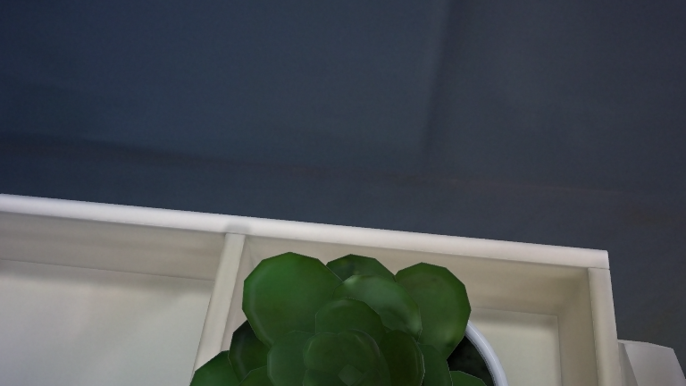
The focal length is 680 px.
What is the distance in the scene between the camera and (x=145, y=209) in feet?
0.83

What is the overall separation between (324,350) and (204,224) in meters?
0.13

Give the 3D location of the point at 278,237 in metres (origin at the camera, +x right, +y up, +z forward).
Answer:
(-0.023, -0.016, 0.245)

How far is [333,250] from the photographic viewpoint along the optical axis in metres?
0.25

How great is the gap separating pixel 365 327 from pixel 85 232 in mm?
164

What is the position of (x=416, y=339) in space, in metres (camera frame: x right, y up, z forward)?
(0.015, -0.031, 0.142)

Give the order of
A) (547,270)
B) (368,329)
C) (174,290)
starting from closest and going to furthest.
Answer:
1. (368,329)
2. (547,270)
3. (174,290)

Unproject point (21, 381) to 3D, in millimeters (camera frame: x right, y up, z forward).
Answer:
(-123, -72, 260)

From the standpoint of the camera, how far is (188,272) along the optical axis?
0.28m

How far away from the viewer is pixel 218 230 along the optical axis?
0.25 meters

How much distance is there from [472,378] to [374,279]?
31mm

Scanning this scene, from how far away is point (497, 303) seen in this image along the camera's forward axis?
10.58 inches

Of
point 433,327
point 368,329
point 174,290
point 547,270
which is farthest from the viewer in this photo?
point 174,290

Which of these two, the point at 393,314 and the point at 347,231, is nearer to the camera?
the point at 393,314

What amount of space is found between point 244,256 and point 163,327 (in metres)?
0.05

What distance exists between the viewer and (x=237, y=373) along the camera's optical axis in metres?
0.14

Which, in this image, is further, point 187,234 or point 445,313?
point 187,234

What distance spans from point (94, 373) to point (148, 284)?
40 mm

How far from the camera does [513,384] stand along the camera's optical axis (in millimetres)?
257

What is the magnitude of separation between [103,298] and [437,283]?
17.2 cm

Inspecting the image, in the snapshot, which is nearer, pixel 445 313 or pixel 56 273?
pixel 445 313

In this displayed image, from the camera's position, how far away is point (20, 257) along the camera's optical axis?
0.28m

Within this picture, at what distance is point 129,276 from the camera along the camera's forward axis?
28.4 centimetres
